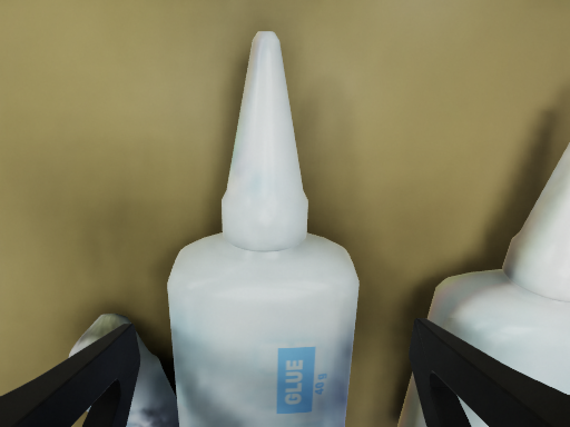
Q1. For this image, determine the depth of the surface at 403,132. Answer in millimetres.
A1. It's roughly 129mm from the lens.

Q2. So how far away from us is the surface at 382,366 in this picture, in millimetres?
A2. It's 163mm away.

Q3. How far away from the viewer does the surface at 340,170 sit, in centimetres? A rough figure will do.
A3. Maybe 13cm.

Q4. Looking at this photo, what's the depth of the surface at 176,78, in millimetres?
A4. Roughly 119mm from the viewpoint.

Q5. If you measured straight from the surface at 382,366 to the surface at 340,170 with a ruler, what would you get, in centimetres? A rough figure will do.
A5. My estimate is 8cm.

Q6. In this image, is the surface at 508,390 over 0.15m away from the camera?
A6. No

